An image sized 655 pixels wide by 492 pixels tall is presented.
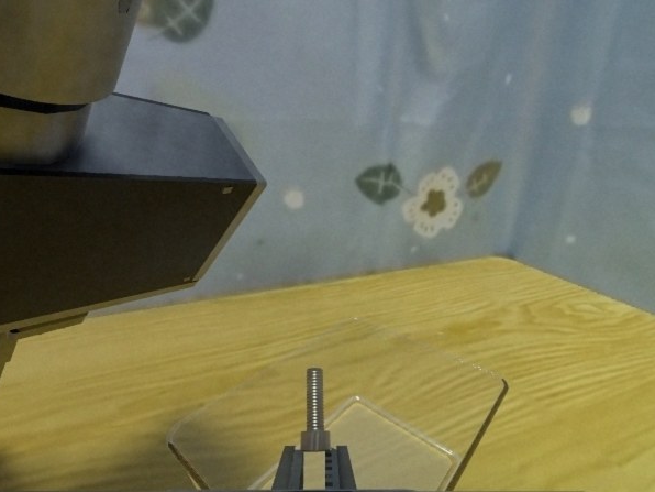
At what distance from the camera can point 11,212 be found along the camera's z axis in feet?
0.281

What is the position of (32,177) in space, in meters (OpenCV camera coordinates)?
(-0.071, -0.016, 0.081)

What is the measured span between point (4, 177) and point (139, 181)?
0.098ft

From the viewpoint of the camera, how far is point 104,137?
10.3cm

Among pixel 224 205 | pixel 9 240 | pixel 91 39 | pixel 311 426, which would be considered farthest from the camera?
pixel 224 205

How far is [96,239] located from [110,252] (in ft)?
0.034

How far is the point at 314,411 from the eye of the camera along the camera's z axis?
117mm

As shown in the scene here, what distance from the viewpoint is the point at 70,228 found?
10.1cm

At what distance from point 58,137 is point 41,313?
0.077 metres

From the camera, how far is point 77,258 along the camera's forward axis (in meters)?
0.113

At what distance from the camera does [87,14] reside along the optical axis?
0.063m

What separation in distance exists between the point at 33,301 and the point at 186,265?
0.056m

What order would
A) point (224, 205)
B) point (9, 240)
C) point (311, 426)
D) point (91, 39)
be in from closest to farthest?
1. point (91, 39)
2. point (9, 240)
3. point (311, 426)
4. point (224, 205)

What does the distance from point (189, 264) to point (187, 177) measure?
0.189 feet

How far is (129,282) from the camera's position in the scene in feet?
0.467

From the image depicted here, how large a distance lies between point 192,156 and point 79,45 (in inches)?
2.29

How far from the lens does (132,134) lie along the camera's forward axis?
0.112 meters

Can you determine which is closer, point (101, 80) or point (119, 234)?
point (101, 80)

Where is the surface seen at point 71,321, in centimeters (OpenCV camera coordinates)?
(-11.0, 3.2, 14.6)

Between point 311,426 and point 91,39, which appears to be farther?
point 311,426

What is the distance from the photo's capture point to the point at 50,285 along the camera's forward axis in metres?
0.116

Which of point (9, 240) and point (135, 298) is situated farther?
point (135, 298)

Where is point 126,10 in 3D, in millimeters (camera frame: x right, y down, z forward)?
(-41, -48, 70)
